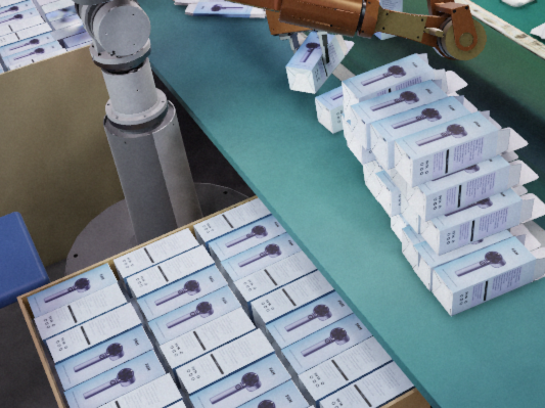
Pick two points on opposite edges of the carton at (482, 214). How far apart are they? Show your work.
True span ≈ 6.5 cm
Edge pixels: (478, 201), (490, 236)
Apparent span = sqrt((490 - 478)^2 + (236 - 201)^2) = 37 px
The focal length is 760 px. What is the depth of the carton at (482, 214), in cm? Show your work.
Distance = focal length * true span / apparent span = 760 * 6.5 / 37 = 133.5 cm
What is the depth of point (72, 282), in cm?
144.6
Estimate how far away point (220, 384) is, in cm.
125.1
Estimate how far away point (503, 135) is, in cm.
124.1
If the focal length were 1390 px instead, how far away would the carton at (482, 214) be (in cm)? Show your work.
Distance = focal length * true span / apparent span = 1390 * 6.5 / 37 = 244.2 cm
